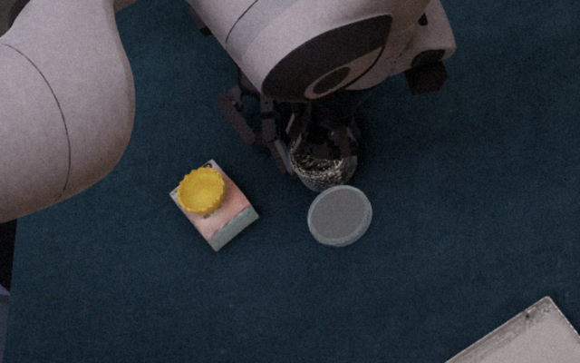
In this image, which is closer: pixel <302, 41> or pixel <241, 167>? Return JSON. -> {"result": "pixel <302, 41>"}
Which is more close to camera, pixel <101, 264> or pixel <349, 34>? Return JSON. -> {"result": "pixel <349, 34>"}
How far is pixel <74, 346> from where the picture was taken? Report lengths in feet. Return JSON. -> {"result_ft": 5}
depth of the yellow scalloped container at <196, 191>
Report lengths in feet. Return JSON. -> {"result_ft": 5}
